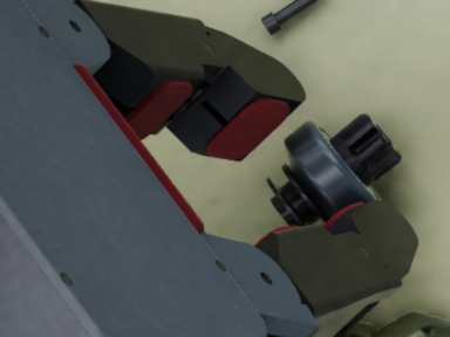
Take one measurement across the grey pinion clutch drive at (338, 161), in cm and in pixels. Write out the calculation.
Real size ≈ 5.3 cm
Edge pixels: (272, 190), (390, 140)
Size in the image = √((390 - 272)² + (190 - 140)²) = 128 px
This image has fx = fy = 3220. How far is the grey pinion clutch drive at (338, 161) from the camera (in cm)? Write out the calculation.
Distance from the camera = focal length · real size / size in the image = 3220 · 5.3 / 128 = 133.3 cm
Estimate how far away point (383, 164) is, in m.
1.318
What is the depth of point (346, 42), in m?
1.368
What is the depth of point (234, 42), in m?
1.303
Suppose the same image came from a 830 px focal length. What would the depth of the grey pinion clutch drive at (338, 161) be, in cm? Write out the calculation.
Distance from the camera = focal length · real size / size in the image = 830 · 5.3 / 128 = 34.4 cm
